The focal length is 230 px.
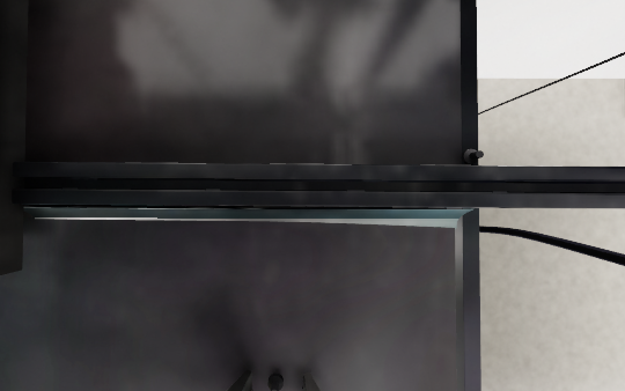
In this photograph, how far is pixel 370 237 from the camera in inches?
4.98

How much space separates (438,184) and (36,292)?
0.721 ft

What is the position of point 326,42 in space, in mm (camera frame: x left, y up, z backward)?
(-8, 86, -128)

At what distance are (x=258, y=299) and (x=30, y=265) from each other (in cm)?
12.6

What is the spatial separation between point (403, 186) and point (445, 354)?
3.75 inches

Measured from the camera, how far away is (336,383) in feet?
0.408

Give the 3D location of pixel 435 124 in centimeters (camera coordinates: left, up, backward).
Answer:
(-6.8, 4.0, -13.0)

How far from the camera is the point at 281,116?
0.414ft

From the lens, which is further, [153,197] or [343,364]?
[343,364]

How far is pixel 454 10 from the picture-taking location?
0.132 metres

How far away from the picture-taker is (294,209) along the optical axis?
0.114 m

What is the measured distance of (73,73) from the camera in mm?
120

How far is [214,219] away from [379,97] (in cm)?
11.3

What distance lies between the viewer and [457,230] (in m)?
0.130

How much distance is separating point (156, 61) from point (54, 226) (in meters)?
0.106

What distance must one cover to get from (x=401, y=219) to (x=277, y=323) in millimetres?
88

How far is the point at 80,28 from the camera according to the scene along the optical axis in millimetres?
121

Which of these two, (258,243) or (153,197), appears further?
(258,243)

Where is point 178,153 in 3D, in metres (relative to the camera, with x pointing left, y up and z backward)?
(0.075, 0.023, -0.123)

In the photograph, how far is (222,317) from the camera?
0.122m

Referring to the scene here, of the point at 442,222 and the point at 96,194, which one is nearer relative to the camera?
the point at 96,194
